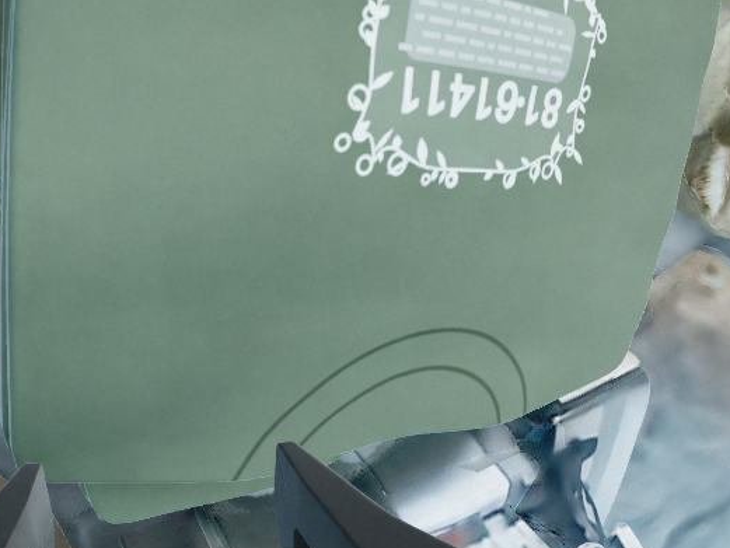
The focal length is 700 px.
Question: Where along the depth axis is the spot at (664,154), counting from the camera?
[A] 0.58m
[B] 0.42m
[C] 0.30m
[D] 0.21m
Answer: [C] 0.30m

Question: Where along the depth axis is the spot at (548,453), counting from the camera?
[A] 0.24m
[B] 0.45m
Answer: [B] 0.45m

Question: Where along the depth axis is the spot at (41,439), counting from the camera?
[A] 0.40m
[B] 0.27m
[C] 0.59m
[D] 0.18m
Answer: [D] 0.18m

Question: Where along the depth axis is the spot at (377,196), counting from the camera?
[A] 0.45m
[B] 0.21m
[C] 0.95m
Answer: [B] 0.21m

